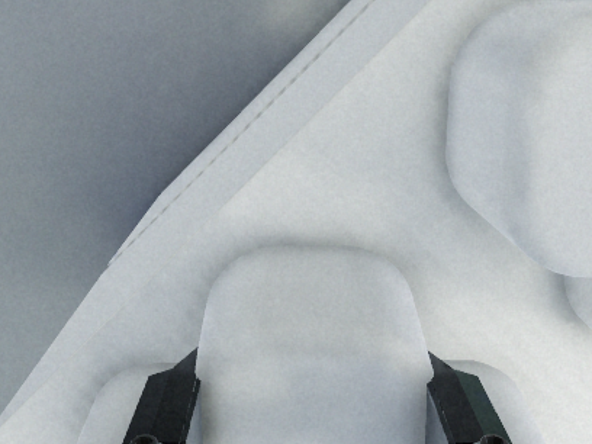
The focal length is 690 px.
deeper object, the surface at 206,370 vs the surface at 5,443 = The surface at 5,443.
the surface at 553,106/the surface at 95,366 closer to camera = The surface at 553,106.
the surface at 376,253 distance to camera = 20.2 cm.
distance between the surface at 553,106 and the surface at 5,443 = 19.0 cm.
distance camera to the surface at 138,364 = 21.2 cm.
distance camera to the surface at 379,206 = 19.8 cm.
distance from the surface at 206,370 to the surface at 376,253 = 6.8 cm.
